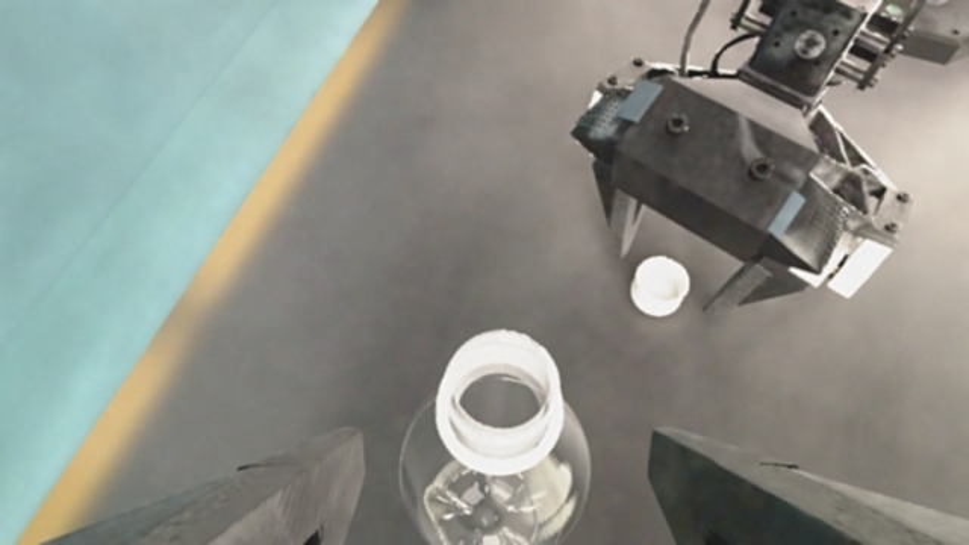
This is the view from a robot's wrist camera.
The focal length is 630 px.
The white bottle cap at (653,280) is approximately 3.1 cm in width.
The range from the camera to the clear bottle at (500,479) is 16.0 cm.
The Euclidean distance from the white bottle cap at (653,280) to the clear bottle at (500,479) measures 25.0 cm.
